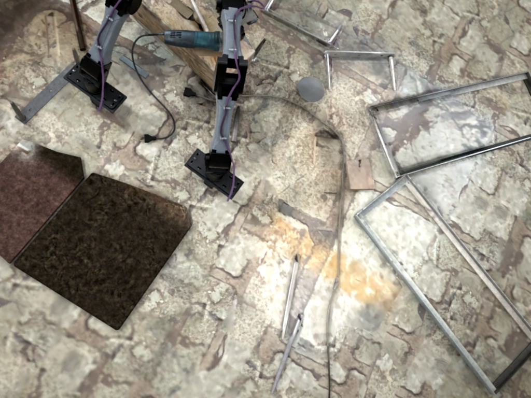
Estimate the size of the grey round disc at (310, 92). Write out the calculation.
Real size ≈ 11.6 cm
Edges: (310, 76), (310, 102)
Size in the image = 102 - 76 = 26 px
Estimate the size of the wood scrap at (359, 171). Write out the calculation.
Real size ≈ 13.0 cm
Edges: (357, 159), (362, 190)
Size in the image = √((362 - 357)² + (190 - 159)²) = 31 px
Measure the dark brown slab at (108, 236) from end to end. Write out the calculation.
Real size ≈ 45.5 cm
Edges: (65, 298), (141, 189)
Size in the image = √((141 - 65)² + (298 - 189)²) = 133 px
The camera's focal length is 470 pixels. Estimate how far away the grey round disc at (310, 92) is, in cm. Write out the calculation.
Distance from the camera = focal length · real size / size in the image = 470 · 11.6 / 26 = 209.7 cm
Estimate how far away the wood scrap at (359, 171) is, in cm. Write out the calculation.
Distance from the camera = focal length · real size / size in the image = 470 · 13.0 / 31 = 197.1 cm
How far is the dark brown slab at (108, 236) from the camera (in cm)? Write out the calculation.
Distance from the camera = focal length · real size / size in the image = 470 · 45.5 / 133 = 160.8 cm
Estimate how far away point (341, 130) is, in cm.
200.6
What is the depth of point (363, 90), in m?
2.077
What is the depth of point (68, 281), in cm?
161.2
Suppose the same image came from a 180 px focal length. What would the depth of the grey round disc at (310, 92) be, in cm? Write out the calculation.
Distance from the camera = focal length · real size / size in the image = 180 · 11.6 / 26 = 80.3 cm
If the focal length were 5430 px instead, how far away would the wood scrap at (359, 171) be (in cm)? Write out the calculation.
Distance from the camera = focal length · real size / size in the image = 5430 · 13.0 / 31 = 2277.1 cm
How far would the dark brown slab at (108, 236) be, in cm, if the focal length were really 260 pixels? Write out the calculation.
Distance from the camera = focal length · real size / size in the image = 260 · 45.5 / 133 = 88.9 cm
